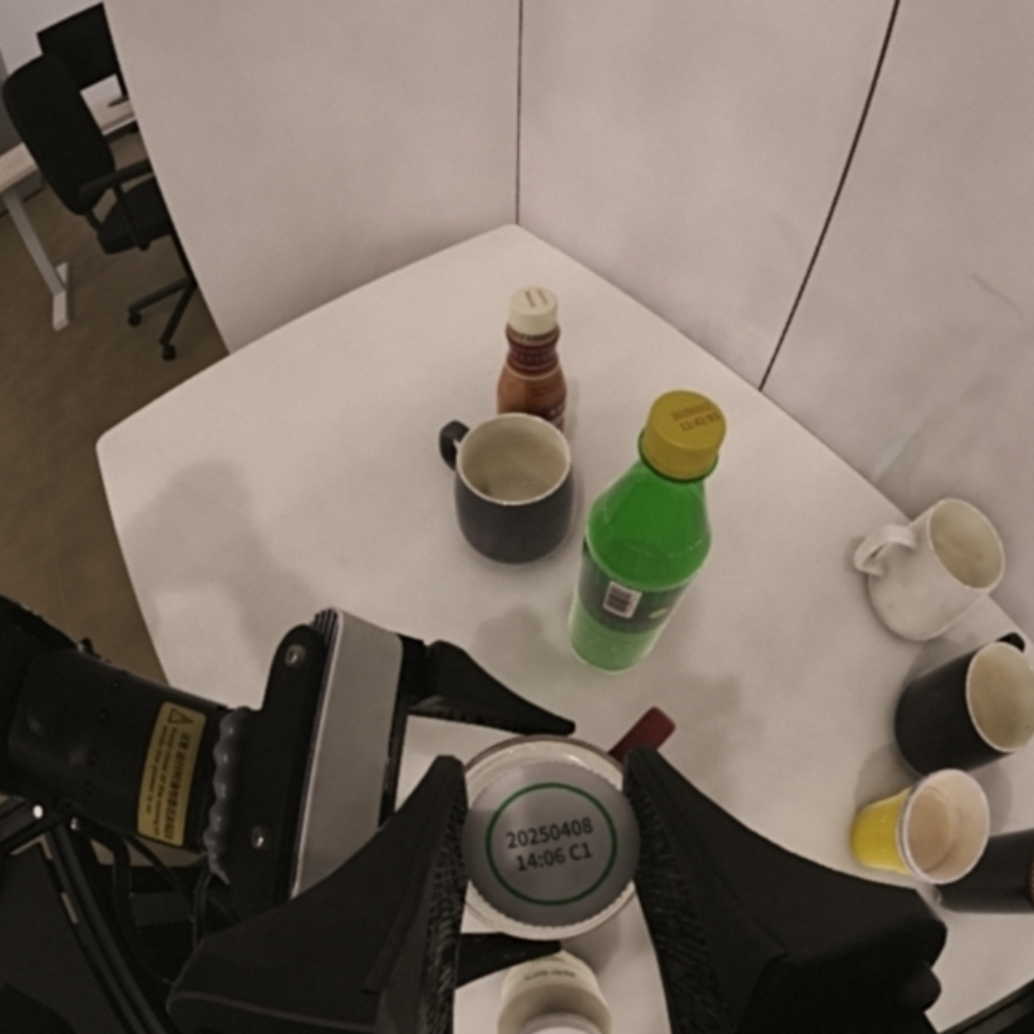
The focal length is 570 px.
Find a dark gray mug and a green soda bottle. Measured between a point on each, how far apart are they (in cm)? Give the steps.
Dark gray mug: pixel (494, 484), depth ≈ 47.2 cm
Green soda bottle: pixel (643, 531), depth ≈ 23.8 cm
Offset in the image plane ≈ 8.4 cm
Depth offset = 47.2 - 23.8 = 23.4 cm
Distance = √(offset in the image plane² + depth offset²) = √(8.4² + 23.4²) = 24.9 cm
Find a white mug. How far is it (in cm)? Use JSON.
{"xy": [906, 598], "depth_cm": 37.6}
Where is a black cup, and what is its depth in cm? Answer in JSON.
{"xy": [963, 695], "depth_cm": 28.8}
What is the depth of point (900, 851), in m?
0.240
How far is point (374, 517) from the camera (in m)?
0.460
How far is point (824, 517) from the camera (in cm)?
47.0
